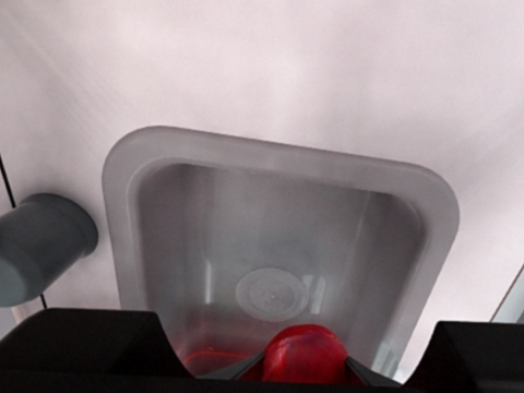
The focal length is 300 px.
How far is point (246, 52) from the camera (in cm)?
12.3
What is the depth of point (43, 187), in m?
0.153
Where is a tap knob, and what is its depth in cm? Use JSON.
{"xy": [38, 238], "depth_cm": 13.3}
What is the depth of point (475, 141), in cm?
13.7
